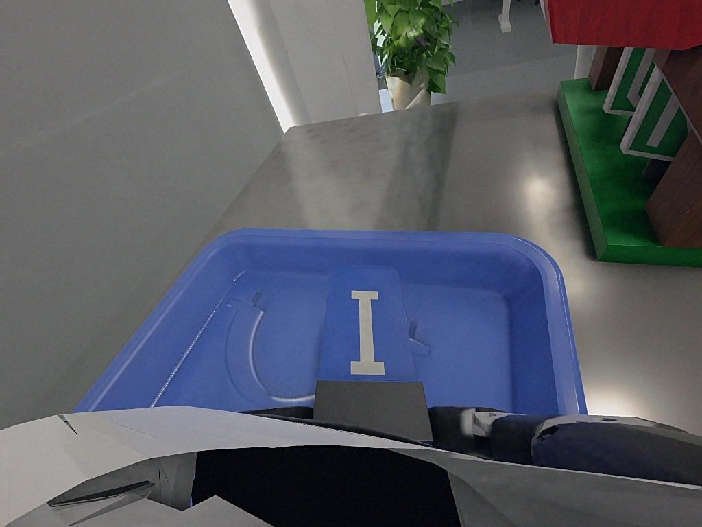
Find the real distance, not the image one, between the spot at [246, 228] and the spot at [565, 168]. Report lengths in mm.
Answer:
I'd say 277 mm.
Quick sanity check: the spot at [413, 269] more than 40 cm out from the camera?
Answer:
no
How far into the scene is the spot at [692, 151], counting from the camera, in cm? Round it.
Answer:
Roughly 15 cm.
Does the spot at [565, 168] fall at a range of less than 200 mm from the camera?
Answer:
no
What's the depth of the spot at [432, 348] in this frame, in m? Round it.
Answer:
The camera is 0.17 m from the spot at [432, 348].
